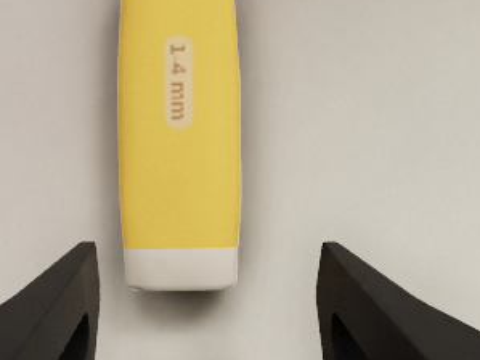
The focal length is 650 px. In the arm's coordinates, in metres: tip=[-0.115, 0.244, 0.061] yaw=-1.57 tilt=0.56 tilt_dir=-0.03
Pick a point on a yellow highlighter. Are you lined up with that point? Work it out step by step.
Yellow highlighter: pixel (161, 238)
Spot straight below the gripper: (206, 260)
Offset right in the picture ≈ -0.009 m
Offset up in the picture ≈ 0.004 m
Picture right, in the arm's axes = (cos(yaw), sin(yaw)) = (cos(-1.57), sin(-1.57)) = (0.001, -1.000)
Picture up, in the arm's axes = (-sin(yaw), cos(yaw)) = (1.000, 0.001)
Move = offset right × picture right + offset up × picture up = -0.009 × (0.001, -1.000) + 0.004 × (1.000, 0.001) = (0.004, 0.009) m
New position = tip + move = (-0.115, 0.244) + (0.004, 0.009) = (-0.111, 0.253) m
Length of the move = √(0.004² + 0.009²) = 0.010 m
Lined up (within 0.02 m)? 0.010 < 0.02, so yes
